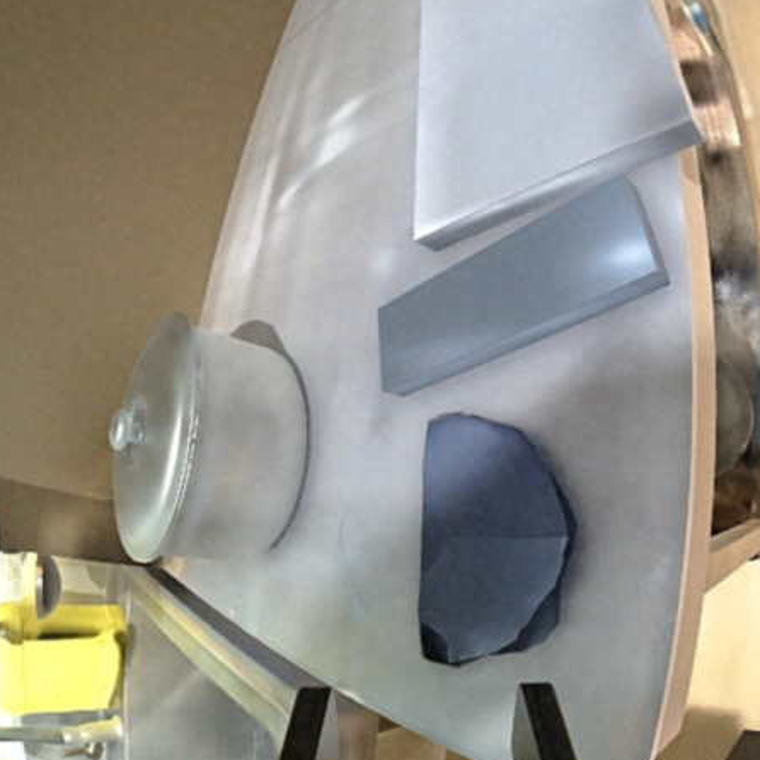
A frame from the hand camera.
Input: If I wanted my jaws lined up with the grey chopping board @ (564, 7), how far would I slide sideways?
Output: 8 centimeters right to line up with the grey chopping board @ (564, 7).
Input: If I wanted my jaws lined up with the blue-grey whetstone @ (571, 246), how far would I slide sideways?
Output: 6 centimeters right to line up with the blue-grey whetstone @ (571, 246).
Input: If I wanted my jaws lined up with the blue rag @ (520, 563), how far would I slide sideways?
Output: 4 centimeters right to line up with the blue rag @ (520, 563).
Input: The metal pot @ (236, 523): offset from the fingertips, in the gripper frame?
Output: In the end effector's own frame, reaching the metal pot @ (236, 523) takes a move of 12 centimeters left, 5 centimeters down and 21 centimeters forward.
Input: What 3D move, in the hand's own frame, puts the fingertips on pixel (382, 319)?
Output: In the gripper frame, the offset from the fingertips to pixel (382, 319) is 2 centimeters left, 8 centimeters up and 21 centimeters forward.
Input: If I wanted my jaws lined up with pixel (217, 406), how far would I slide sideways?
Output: 12 centimeters left to line up with pixel (217, 406).
